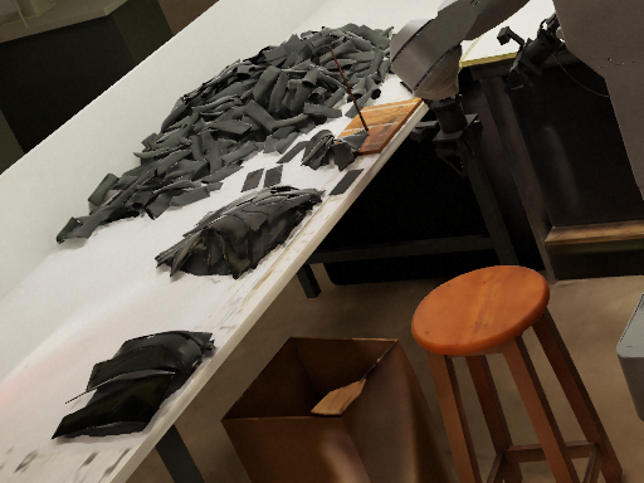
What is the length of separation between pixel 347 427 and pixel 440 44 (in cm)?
95.6

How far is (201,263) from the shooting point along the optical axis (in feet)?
8.950

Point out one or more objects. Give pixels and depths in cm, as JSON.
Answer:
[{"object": "round wooden stool", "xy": [479, 315], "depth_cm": 243.8}, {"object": "dark grey sleeve", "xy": [331, 112], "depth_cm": 327.6}, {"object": "flat black strip", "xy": [346, 181], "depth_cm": 285.6}]

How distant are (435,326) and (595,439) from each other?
0.512m

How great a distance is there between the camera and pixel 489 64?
128.54 inches

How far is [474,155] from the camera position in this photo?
263.0cm

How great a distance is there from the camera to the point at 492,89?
3354 millimetres

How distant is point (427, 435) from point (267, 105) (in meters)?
1.032

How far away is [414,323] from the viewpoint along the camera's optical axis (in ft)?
8.224

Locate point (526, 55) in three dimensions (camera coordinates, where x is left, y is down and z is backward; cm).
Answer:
(-49.2, -44.7, -293.3)

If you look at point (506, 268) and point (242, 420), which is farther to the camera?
point (242, 420)

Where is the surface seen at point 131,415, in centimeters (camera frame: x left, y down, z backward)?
(34.9, 31.9, -223.2)

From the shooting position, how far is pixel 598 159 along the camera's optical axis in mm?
3368

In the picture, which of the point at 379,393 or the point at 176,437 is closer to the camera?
the point at 176,437

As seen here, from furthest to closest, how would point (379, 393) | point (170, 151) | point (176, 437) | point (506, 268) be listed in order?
point (170, 151)
point (379, 393)
point (506, 268)
point (176, 437)

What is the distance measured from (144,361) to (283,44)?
150.4 centimetres

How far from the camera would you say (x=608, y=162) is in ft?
11.023

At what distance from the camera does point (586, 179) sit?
3422 mm
